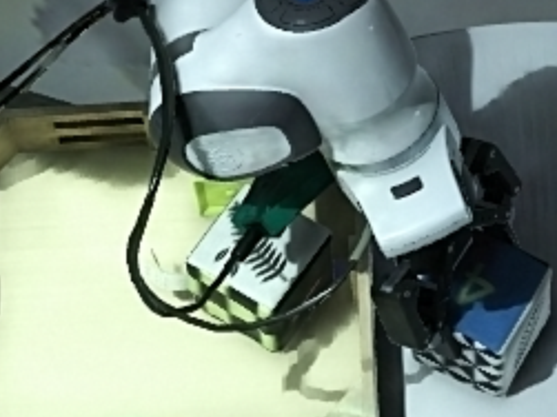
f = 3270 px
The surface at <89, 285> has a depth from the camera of 7.9 feet.
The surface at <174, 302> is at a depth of 7.9 feet.
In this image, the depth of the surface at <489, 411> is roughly 7.7 feet.
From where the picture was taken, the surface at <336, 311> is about 7.8 feet away.
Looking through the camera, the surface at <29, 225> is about 8.0 feet away.
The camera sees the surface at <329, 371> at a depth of 7.7 feet.
